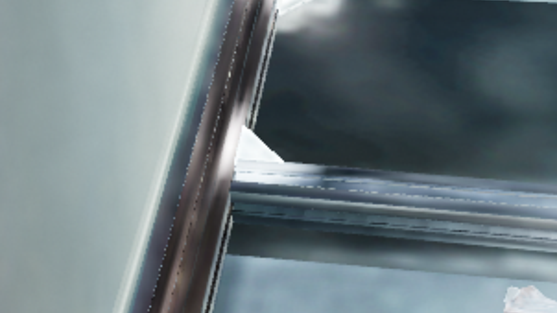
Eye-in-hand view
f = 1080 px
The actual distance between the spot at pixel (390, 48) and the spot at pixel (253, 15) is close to sixty-eight millimetres.
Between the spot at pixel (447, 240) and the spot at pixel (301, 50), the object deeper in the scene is the spot at pixel (301, 50).
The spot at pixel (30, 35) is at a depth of two hundred seventy-four millimetres.
